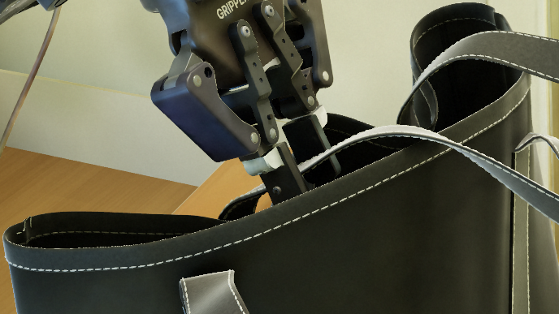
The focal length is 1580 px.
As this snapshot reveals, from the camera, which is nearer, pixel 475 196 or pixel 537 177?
pixel 475 196

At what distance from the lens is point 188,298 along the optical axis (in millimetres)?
753

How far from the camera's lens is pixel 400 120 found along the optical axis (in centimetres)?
97.4

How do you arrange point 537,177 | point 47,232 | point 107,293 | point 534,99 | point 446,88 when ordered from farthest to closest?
point 534,99 > point 446,88 > point 537,177 > point 47,232 > point 107,293

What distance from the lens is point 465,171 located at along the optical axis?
0.842m

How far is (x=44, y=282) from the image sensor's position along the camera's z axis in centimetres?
79.7

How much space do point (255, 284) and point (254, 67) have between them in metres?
0.115

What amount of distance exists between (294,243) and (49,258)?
123mm

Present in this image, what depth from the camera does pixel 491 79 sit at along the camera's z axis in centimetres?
104.6

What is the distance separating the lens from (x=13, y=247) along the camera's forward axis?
799mm

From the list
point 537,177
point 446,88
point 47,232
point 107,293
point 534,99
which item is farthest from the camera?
point 534,99

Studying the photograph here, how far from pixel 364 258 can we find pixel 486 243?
0.106 m

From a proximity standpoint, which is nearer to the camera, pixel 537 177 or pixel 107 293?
pixel 107 293

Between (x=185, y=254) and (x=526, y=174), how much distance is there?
0.788 feet

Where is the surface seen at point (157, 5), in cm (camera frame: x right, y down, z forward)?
(-6.3, -7.8, 80.9)

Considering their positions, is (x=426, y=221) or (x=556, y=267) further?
(x=556, y=267)

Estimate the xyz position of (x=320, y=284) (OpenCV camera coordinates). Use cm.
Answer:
(2.1, 6.5, 80.1)

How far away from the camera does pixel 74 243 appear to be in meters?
0.861

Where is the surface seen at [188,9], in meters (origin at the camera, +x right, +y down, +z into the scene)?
(-0.046, -0.075, 0.800)

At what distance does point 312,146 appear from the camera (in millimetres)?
865

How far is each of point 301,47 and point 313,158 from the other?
64 millimetres

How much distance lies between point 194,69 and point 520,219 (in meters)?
0.239

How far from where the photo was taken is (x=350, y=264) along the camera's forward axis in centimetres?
80.4
